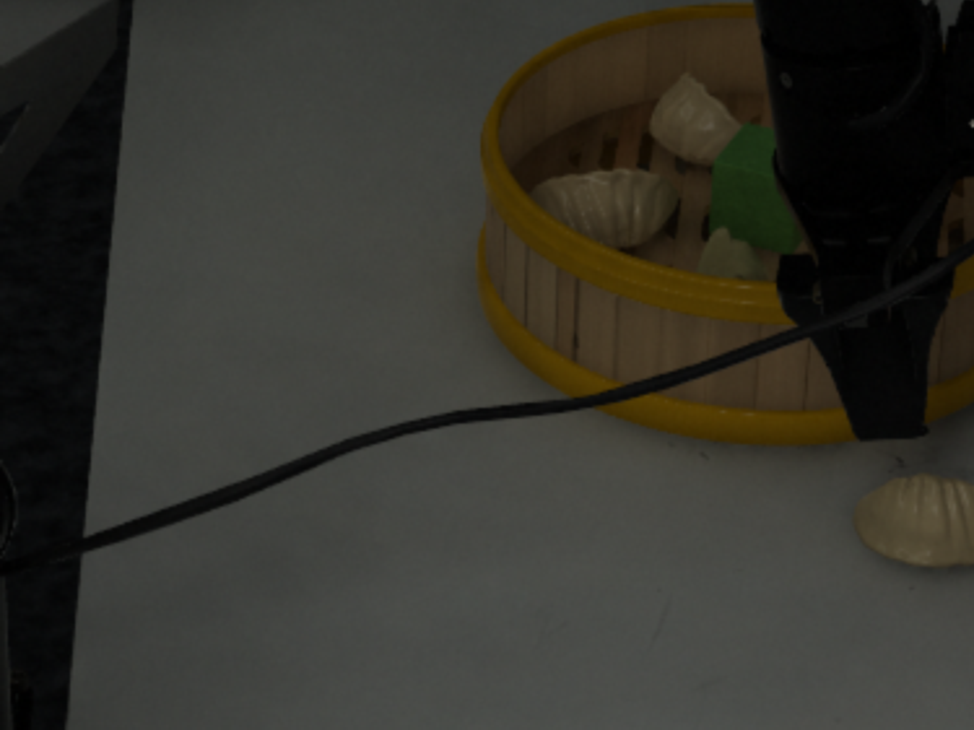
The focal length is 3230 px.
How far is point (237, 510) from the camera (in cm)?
110.4
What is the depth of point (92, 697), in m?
1.015
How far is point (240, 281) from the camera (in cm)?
122.8
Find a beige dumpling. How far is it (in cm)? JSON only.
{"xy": [902, 533], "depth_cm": 110.2}
